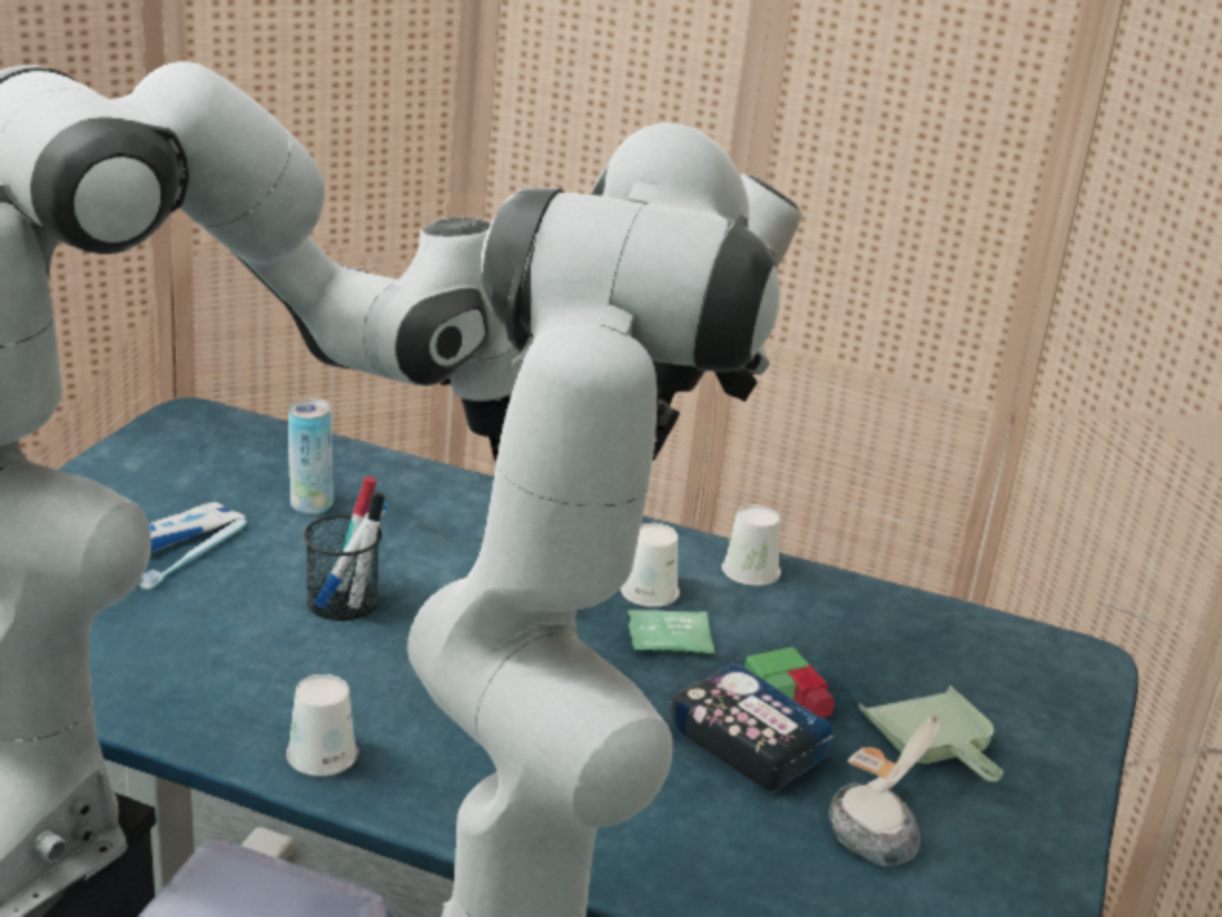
- How wide does the hand have to open to take the white paper cup @ 312,734?
A: 0.04 m
B: 0.06 m
- B
- What is the maximum extent of the dark blue sanitary pad pack @ 701,711?
A: 0.73 m
B: 0.34 m
C: 0.15 m
- C
- Find the real distance, not the image one, between the black mesh pen holder @ 333,608 and the white paper cup @ 312,734.
A: 0.57 m
B: 0.30 m
C: 2.10 m
D: 1.09 m
- B
- length the white paper cup @ 312,734 please
A: 0.04 m
B: 0.06 m
C: 0.16 m
D: 0.10 m
- D
- Tell which is farther away: the black mesh pen holder or the white paper cup @ 312,734.
A: the white paper cup
B: the black mesh pen holder
- B
- In three-dimensional space, how far apart are the dark blue sanitary pad pack @ 701,711 and the white handled scrub brush @ 877,809?
A: 0.45 m
B: 0.22 m
C: 0.93 m
D: 0.10 m
- B
